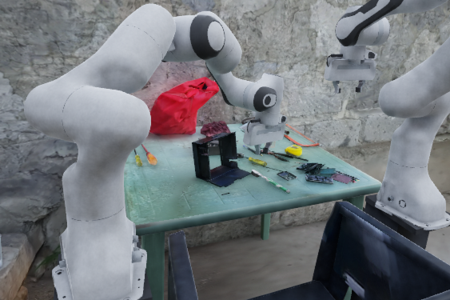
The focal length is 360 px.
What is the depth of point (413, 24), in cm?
221.8
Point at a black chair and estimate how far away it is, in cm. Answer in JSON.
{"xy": [373, 259], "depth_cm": 99.7}
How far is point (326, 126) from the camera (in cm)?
218.3
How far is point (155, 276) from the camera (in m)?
1.051
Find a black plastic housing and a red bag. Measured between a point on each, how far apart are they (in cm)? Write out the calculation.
Black plastic housing: at (221, 172), depth: about 128.2 cm
Red bag: at (185, 95), depth: about 152.6 cm
Difference across the image: about 34.9 cm
Depth difference = 152.6 - 128.2 = 24.4 cm
Distance = sqrt(difference across the image^2 + depth difference^2) = sqrt(34.9^2 + 24.4^2) = 42.6 cm
